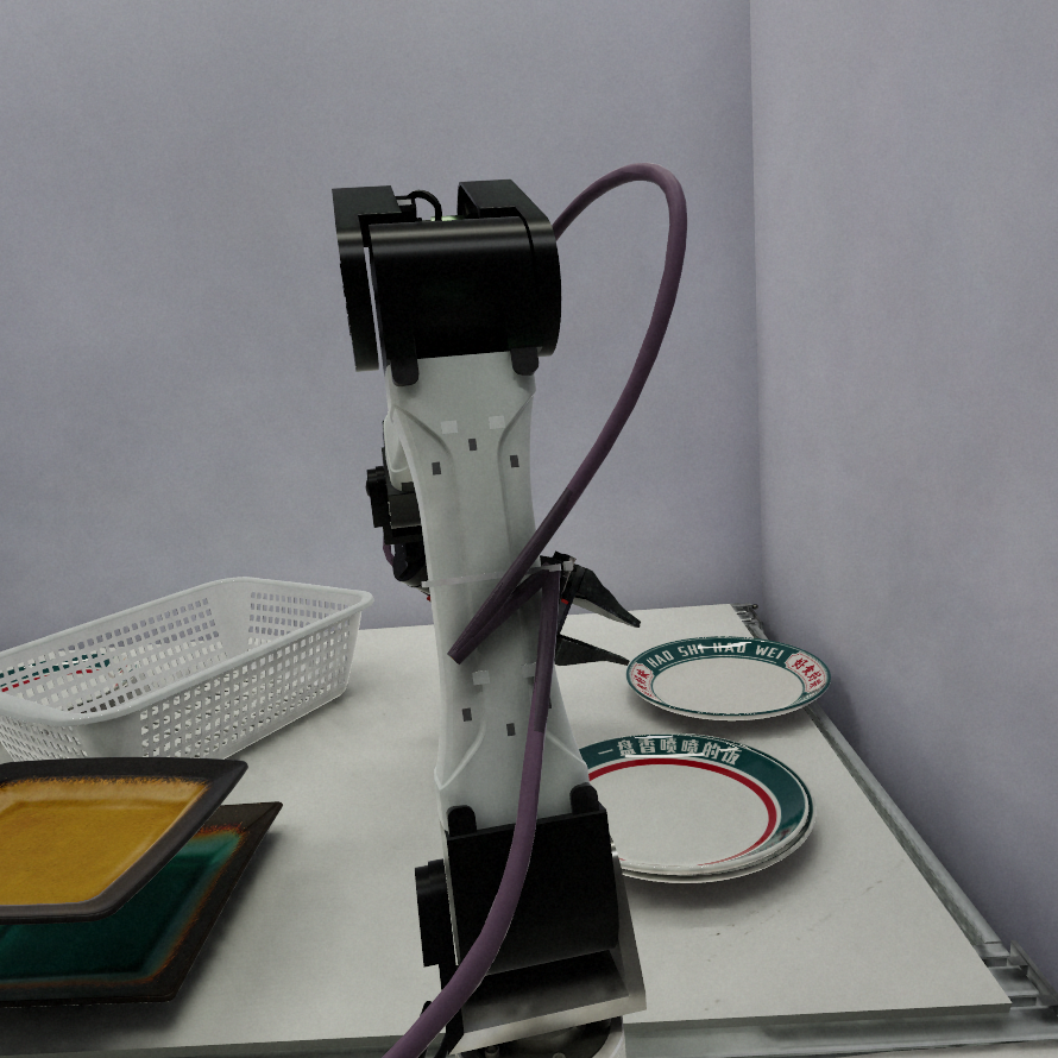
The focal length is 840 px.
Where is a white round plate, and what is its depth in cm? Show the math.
Position in the image: (778, 673)
Endpoints: (626, 678), (830, 678)
Size in pixels = 830 - 626 = 204 px
Actual size: about 19.9 cm
Distance = focal length * actual size / size in pixels = 840 * 19.9 / 204 = 81.9 cm
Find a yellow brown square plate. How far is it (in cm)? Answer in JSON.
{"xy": [38, 851], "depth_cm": 53.2}
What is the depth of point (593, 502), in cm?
112.5
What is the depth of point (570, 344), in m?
1.08
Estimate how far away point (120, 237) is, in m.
1.06
